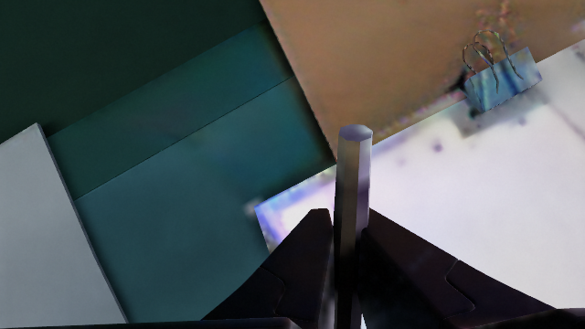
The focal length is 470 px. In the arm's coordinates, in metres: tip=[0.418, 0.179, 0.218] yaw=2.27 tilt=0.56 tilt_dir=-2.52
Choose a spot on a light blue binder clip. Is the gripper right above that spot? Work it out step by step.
Light blue binder clip: at (487, 84)
Going straight down, the gripper lands at: (305, 245)
Gap right in the image ≈ 0.100 m
Gap up in the image ≈ 0.080 m
Image right, in the arm's axes = (cos(yaw), sin(yaw)) = (cos(2.27), sin(2.27)) = (-0.644, 0.765)
Image up, in the arm's axes = (-sin(yaw), cos(yaw)) = (-0.765, -0.644)
Move = gap right × image right + gap up × image up = 0.100 × (-0.644, 0.765) + 0.080 × (-0.765, -0.644) = (-0.126, 0.025) m
Goal = tip + move = (0.418, 0.179) + (-0.126, 0.025) = (0.292, 0.204) m
Distance to move = √((-0.126)² + 0.025²) = 0.128 m
Lined up (within 0.02 m)? 0.128 ≥ 0.02, so no
